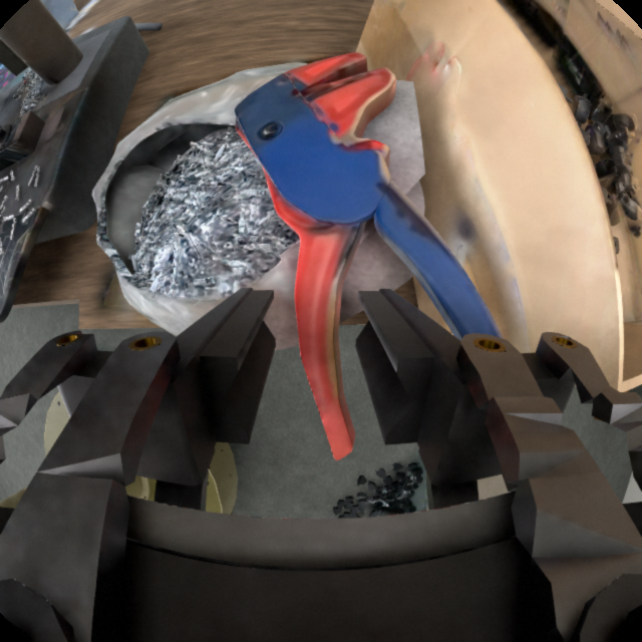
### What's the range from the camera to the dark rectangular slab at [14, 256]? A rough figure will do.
13 cm

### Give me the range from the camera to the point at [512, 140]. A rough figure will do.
9 cm

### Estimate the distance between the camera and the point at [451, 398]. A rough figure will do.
5 cm

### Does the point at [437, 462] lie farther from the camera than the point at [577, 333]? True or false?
false

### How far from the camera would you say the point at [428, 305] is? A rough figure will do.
19 cm

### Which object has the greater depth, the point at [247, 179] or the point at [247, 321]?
the point at [247, 179]

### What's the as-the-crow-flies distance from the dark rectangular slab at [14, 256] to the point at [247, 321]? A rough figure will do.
22 cm

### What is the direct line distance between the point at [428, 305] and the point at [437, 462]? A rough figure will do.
15 cm

